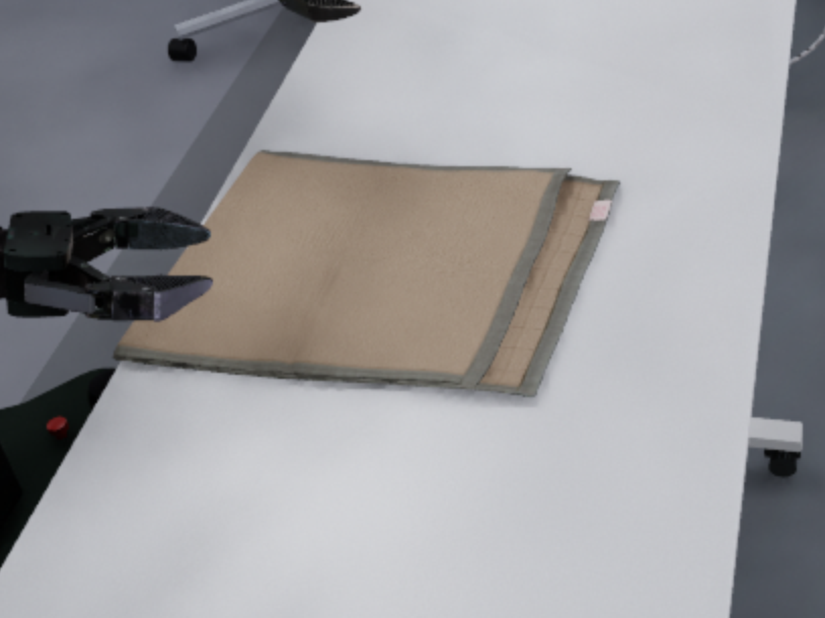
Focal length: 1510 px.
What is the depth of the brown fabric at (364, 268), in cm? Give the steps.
Physical size ≈ 41.3 cm
Opposite edges: (180, 256), (579, 284)
Apparent size = √((579 - 180)² + (284 - 256)²) = 400 px
Depth = focal length · physical size / apparent size = 1510 · 41.3 / 400 = 155.9 cm
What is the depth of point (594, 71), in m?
1.756
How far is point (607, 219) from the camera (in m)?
1.526
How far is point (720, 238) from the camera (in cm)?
149.0
